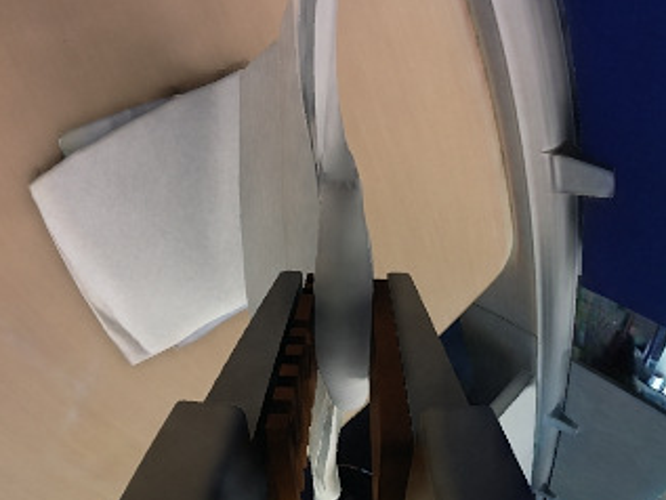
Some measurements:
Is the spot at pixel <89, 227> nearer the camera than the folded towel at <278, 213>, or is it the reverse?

the folded towel at <278, 213>

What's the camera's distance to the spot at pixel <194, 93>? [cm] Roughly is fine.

21 cm

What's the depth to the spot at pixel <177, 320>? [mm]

250 mm

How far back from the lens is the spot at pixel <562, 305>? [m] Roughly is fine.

0.51 m

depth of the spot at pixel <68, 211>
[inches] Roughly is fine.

8 in

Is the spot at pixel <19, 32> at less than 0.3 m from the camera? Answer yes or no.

yes

